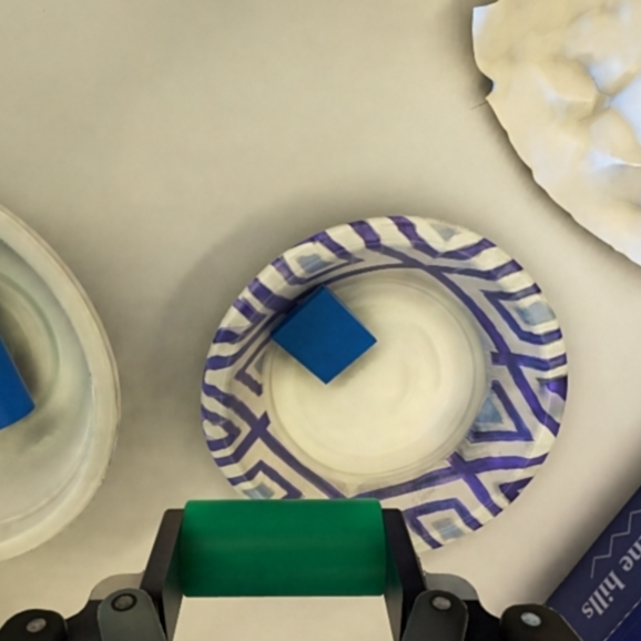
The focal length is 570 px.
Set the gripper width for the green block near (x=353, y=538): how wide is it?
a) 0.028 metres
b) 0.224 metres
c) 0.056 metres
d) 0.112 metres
a
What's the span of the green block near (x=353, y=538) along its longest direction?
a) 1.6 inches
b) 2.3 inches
b
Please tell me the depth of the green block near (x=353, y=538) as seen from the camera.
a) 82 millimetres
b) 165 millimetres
b
